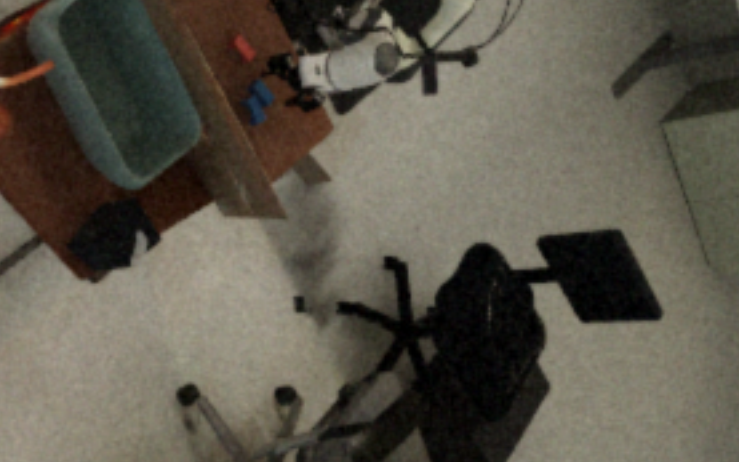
depth of the black case near x=129, y=225:
2.1 m.
sensor-to-black chair near x=612, y=295 distance:
3.4 m.
distance between the cardboard backdrop near x=238, y=177 and the teal tub near x=84, y=54:
0.4 m.
depth at the cardboard backdrop near x=238, y=177:
2.3 m.
Euclidean distance the black case near x=129, y=225 to the black chair near x=612, y=295:
1.8 m.
camera-to-teal tub near x=84, y=54 distance:
2.3 m.
camera distance point x=500, y=407 minus point x=270, y=196:
1.2 m.
